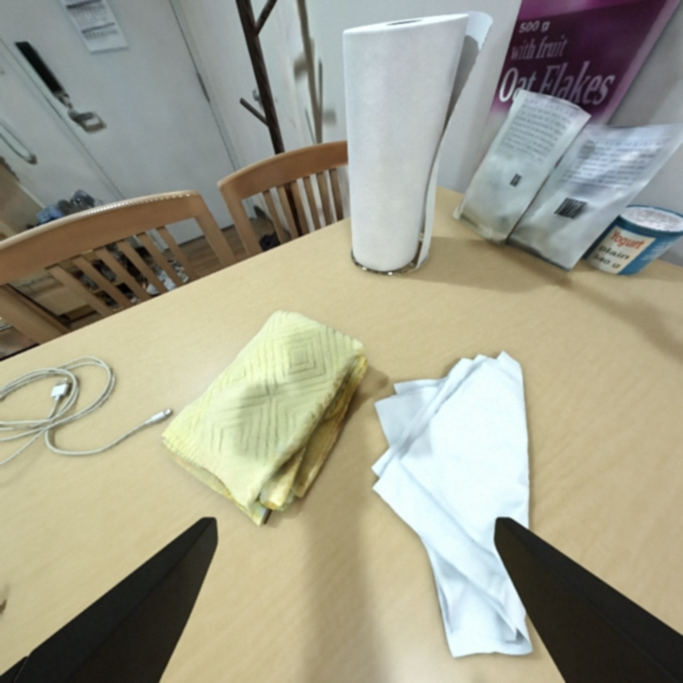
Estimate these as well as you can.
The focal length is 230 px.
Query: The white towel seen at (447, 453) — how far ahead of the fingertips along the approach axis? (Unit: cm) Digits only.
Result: 15.6
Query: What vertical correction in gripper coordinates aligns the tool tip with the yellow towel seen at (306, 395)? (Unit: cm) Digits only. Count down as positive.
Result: 2.7
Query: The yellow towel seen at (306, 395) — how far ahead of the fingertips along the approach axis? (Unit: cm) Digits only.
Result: 19.4
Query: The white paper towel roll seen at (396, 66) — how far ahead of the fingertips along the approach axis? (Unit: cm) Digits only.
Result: 20.2
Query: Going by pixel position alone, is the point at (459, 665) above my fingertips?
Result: no
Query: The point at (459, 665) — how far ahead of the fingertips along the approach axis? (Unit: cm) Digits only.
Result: 7.3
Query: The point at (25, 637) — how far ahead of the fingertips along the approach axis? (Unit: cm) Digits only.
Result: 9.8
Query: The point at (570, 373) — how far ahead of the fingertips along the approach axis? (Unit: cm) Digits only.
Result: 22.0
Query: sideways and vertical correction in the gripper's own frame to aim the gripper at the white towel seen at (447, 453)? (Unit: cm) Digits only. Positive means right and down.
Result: [10.6, 7.7]
